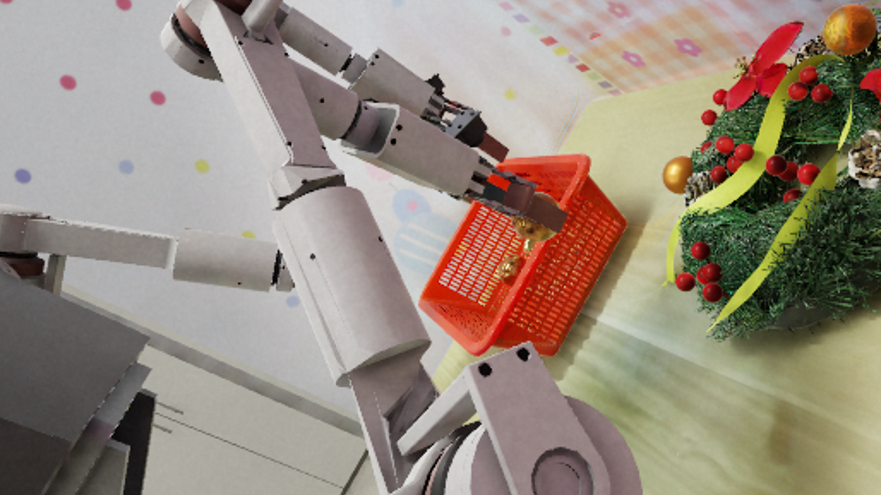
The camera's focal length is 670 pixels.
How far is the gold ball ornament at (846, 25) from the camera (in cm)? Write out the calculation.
Physical size ≈ 3.8 cm
Edge pixels: (832, 12), (867, 46)
Apparent size = √((867 − 832)² + (46 − 12)²) = 49 px
Distance = focal length × physical size ÷ apparent size = 670 × 3.8 ÷ 49 = 52.0 cm
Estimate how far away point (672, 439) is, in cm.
58.7
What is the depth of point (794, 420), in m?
0.49
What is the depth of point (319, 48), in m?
0.76
